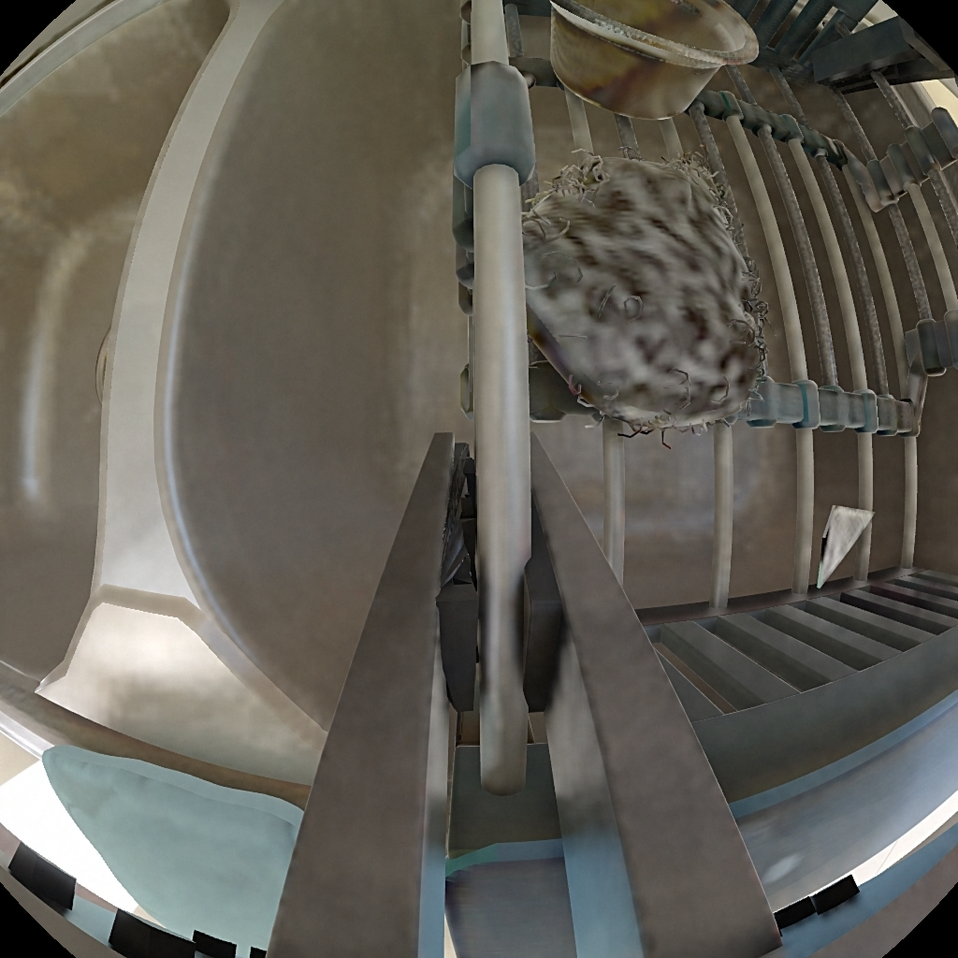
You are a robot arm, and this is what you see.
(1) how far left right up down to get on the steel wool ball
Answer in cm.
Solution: Right: 4.0 cm / up: 3.0 cm.
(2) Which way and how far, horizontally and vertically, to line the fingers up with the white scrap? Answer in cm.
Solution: Right: 12.9 cm / down: 2.8 cm.
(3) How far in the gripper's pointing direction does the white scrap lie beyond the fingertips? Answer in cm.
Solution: 1.3 cm.
